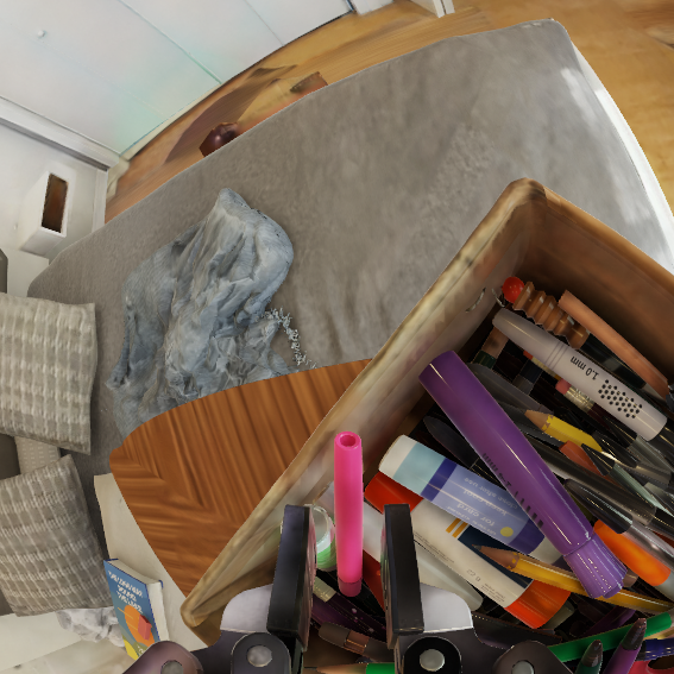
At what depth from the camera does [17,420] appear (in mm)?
915

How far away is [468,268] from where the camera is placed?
0.100m

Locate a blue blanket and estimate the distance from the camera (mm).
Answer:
(182, 291), 850 mm

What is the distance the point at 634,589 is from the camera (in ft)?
0.396

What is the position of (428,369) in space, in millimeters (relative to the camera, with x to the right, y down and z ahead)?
(36, 13, 150)

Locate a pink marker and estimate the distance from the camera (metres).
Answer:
(353, 471), 0.105 metres

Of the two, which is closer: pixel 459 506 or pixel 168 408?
pixel 459 506

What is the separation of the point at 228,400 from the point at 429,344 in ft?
0.561

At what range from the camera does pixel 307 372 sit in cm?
23.3

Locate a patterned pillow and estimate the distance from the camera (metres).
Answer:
[60,345], 0.979 metres

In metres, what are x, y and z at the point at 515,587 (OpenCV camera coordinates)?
(0.070, 0.102, 0.125)

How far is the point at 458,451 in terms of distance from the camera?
0.163 m

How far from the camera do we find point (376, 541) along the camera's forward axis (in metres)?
0.142

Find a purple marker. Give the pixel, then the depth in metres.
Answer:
(451, 383), 0.144 metres

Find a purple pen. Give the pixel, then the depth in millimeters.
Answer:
[622, 656], 86 millimeters

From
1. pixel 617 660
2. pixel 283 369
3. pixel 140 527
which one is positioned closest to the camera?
pixel 617 660

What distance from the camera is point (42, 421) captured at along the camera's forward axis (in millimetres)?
931

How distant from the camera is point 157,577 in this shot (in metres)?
0.580

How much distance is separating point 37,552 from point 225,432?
113.1 cm

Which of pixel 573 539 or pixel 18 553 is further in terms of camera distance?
pixel 18 553

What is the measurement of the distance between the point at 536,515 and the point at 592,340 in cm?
7.2

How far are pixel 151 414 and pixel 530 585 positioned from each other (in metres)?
0.854
